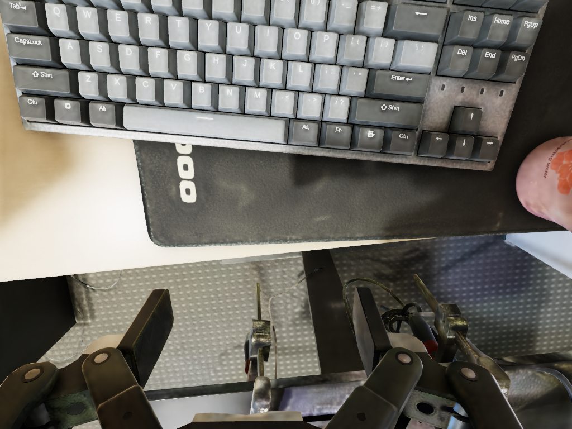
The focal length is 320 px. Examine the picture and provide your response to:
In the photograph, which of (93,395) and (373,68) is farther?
(373,68)

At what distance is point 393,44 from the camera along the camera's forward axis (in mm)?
208

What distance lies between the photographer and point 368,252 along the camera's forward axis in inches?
44.57

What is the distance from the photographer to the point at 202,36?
206 millimetres

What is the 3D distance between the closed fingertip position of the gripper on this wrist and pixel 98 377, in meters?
0.082

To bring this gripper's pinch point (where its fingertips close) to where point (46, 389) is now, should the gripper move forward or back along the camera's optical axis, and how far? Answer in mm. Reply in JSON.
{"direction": "back", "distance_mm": 67}

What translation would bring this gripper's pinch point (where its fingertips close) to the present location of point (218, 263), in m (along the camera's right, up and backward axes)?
(-0.230, -0.136, -0.967)

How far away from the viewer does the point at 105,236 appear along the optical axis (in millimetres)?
281

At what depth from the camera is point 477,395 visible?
0.303 feet

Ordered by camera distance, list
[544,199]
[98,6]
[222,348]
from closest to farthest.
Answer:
[98,6] → [544,199] → [222,348]

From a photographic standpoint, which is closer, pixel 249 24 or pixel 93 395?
pixel 93 395

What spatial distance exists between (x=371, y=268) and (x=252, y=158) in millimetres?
981

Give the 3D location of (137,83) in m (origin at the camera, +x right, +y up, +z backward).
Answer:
(-0.101, 0.089, -0.216)

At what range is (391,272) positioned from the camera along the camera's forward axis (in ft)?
3.794

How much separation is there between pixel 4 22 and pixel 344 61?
0.219 meters

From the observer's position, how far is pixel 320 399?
367mm

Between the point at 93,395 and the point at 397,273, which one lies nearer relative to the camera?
the point at 93,395

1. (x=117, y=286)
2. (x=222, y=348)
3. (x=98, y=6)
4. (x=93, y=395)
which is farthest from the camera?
(x=222, y=348)

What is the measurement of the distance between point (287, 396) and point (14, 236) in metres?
0.318

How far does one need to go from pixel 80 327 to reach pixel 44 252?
1132mm

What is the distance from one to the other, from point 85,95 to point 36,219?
129 mm

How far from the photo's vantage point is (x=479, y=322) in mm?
1222

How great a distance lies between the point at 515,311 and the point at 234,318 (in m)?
1.068

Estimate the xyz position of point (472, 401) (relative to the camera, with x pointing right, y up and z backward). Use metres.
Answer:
(0.053, -0.053, -0.091)

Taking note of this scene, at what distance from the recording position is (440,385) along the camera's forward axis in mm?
102

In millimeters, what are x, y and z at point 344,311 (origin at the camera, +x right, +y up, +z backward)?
(115, -190, -620)

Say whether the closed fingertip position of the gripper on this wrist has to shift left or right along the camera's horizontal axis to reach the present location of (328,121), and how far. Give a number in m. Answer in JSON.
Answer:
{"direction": "right", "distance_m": 0.044}
